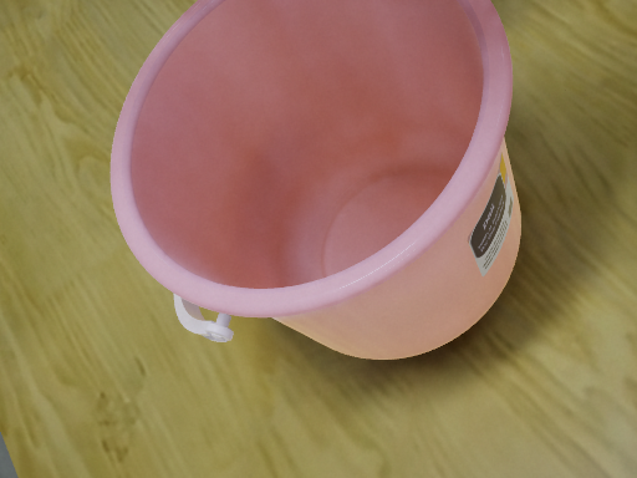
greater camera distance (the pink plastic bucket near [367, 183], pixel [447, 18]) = pink plastic bucket near [367, 183]
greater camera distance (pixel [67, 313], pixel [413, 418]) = pixel [67, 313]
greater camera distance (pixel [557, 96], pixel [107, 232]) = pixel [107, 232]
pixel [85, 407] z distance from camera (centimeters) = 61
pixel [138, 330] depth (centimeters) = 62
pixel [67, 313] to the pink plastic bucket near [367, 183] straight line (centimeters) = 25
